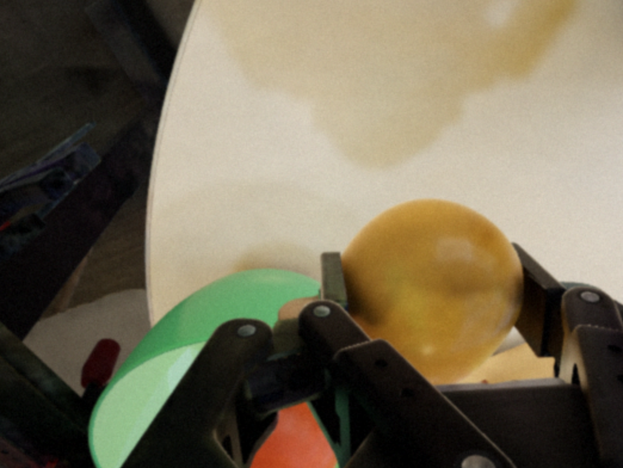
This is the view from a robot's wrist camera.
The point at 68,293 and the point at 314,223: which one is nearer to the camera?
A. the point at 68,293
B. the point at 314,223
B
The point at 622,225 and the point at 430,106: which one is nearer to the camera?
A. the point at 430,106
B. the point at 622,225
A
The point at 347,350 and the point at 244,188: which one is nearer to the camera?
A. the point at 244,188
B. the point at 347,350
B
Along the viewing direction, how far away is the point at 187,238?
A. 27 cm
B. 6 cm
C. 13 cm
A
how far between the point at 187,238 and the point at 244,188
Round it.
5 cm
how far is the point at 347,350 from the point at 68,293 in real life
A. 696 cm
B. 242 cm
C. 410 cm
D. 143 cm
D
